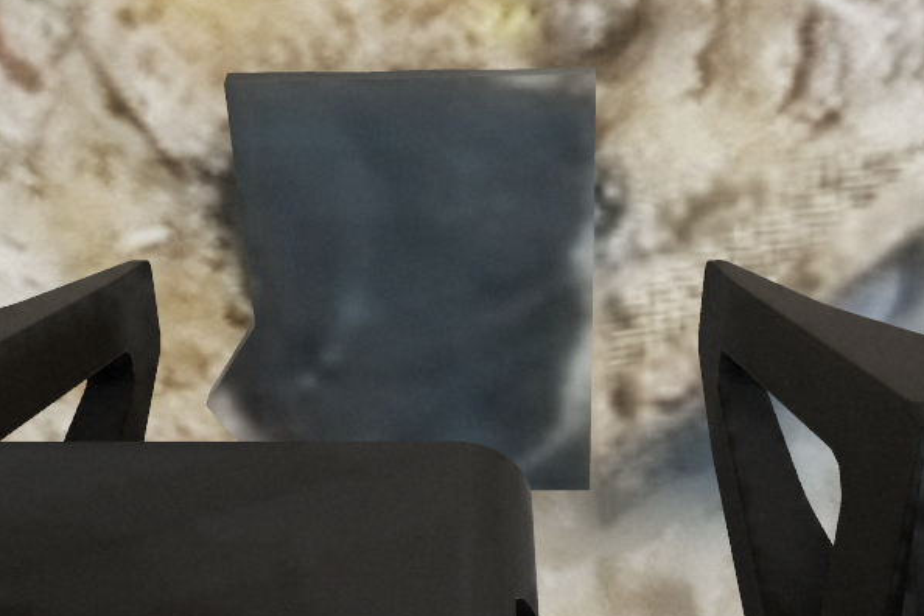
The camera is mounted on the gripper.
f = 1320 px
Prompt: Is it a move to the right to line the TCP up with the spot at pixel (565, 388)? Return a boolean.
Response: true

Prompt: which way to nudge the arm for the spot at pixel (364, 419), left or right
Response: left

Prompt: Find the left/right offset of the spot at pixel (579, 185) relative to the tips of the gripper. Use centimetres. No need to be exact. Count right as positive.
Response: 2

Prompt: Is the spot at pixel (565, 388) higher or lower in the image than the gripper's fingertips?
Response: lower

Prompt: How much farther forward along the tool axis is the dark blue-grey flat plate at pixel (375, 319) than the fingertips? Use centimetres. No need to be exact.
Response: 1

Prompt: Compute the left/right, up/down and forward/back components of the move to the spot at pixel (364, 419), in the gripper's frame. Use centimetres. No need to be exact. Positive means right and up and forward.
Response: [-1, -3, 1]

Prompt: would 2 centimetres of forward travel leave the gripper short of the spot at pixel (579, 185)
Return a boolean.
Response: false

